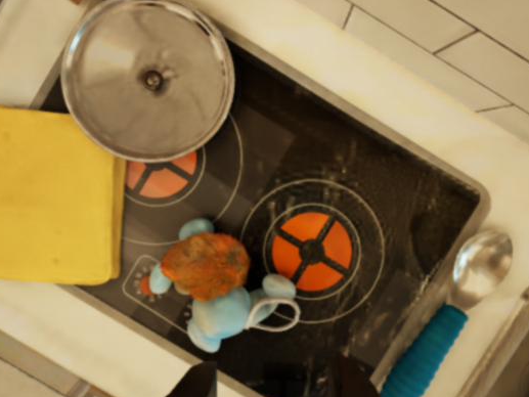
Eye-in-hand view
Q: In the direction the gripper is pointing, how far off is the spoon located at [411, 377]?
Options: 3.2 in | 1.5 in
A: 1.5 in
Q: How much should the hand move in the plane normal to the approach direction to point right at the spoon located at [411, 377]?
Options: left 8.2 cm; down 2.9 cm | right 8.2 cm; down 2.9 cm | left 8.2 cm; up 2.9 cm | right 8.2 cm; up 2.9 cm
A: right 8.2 cm; down 2.9 cm
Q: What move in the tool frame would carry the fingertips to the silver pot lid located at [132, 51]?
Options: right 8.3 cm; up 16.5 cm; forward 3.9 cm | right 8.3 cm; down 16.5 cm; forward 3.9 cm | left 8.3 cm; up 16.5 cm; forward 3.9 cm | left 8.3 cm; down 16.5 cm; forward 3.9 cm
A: left 8.3 cm; up 16.5 cm; forward 3.9 cm
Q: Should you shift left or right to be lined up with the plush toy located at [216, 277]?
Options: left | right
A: left
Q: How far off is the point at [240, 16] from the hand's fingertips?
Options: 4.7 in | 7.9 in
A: 7.9 in
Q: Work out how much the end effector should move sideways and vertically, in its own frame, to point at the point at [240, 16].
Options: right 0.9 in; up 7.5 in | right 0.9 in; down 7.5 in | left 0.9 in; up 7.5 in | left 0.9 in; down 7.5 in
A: left 0.9 in; up 7.5 in
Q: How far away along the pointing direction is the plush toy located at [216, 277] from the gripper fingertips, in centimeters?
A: 1.6 cm
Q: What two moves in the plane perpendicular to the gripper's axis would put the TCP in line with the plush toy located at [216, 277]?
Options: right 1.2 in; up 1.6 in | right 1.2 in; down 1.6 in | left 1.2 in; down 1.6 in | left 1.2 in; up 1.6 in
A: left 1.2 in; up 1.6 in
